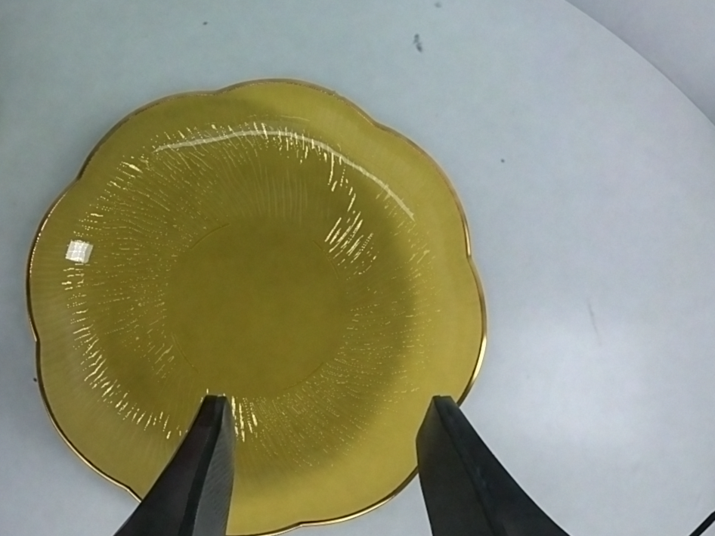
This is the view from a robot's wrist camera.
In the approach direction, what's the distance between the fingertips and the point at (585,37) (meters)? 0.316 m.
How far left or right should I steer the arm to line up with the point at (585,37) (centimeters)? 28.3 cm to the right.
